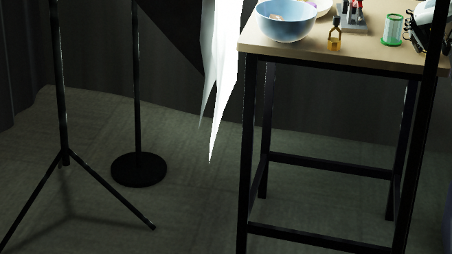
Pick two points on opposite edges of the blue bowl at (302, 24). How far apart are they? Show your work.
Physical size ≈ 13.5 cm
Opposite edges: (256, 21), (315, 21)
Apparent size = 315 − 256 = 59 px
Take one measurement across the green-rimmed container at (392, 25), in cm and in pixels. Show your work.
Physical size ≈ 8.0 cm
Opposite edges: (390, 46), (394, 13)
Apparent size = √((394 − 390)² + (46 − 13)²) = 33 px
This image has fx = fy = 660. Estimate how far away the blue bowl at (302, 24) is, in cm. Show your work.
Depth = focal length × physical size ÷ apparent size = 660 × 13.5 ÷ 59 = 151.0 cm
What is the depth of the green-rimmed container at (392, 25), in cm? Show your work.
Depth = focal length × physical size ÷ apparent size = 660 × 8.0 ÷ 33 = 160.0 cm
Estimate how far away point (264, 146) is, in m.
2.121
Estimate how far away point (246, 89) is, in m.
1.636
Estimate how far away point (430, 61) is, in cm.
109.6
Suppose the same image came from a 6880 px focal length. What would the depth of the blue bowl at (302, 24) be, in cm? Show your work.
Depth = focal length × physical size ÷ apparent size = 6880 × 13.5 ÷ 59 = 1574.2 cm
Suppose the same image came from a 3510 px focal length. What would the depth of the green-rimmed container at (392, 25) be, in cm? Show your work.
Depth = focal length × physical size ÷ apparent size = 3510 × 8.0 ÷ 33 = 850.9 cm
